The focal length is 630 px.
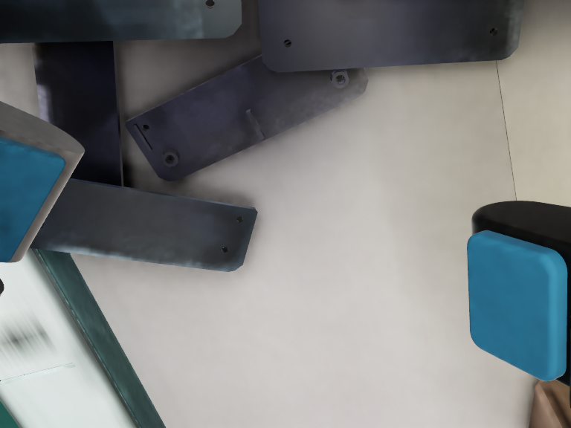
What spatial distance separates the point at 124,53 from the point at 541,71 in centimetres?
14.5

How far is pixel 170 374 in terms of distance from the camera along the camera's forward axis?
0.29 meters

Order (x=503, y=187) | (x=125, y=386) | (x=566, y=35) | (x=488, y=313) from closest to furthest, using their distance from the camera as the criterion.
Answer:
(x=488, y=313) → (x=566, y=35) → (x=503, y=187) → (x=125, y=386)

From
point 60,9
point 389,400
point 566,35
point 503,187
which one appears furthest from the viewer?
point 389,400

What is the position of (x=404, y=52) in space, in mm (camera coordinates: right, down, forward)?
(39, -53, 209)

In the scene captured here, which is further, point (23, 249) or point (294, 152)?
point (294, 152)

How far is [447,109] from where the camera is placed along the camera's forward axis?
229 millimetres

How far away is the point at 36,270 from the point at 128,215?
41 mm

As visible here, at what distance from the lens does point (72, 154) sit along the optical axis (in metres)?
0.11

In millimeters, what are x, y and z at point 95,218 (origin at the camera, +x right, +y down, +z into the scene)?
(-68, 1, 226)

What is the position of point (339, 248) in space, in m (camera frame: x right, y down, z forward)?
(0.022, 0.014, 0.258)

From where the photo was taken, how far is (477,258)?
106mm

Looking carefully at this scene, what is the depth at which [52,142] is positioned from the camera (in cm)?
11.1

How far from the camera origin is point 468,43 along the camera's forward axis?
0.21 metres

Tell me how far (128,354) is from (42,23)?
0.16 meters

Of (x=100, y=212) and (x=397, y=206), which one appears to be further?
(x=397, y=206)

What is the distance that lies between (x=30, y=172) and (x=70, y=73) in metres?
0.12

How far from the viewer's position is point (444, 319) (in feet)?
0.91

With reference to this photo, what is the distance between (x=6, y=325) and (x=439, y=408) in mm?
198

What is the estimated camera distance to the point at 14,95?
0.732 feet

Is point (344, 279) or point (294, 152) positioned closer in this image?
point (294, 152)

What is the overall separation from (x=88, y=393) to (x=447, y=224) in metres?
0.16

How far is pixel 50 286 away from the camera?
23.8cm
